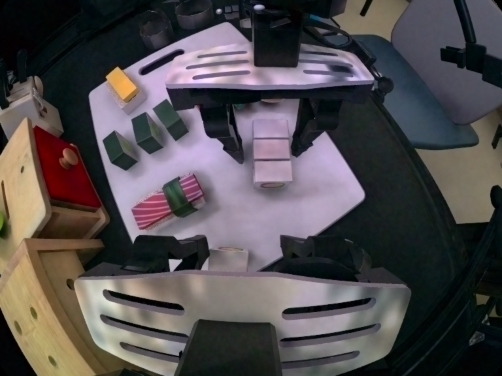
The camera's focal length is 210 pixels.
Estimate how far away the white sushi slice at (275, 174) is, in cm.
19.9
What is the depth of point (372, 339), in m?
0.065
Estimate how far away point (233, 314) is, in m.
0.065
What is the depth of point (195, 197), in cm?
20.0
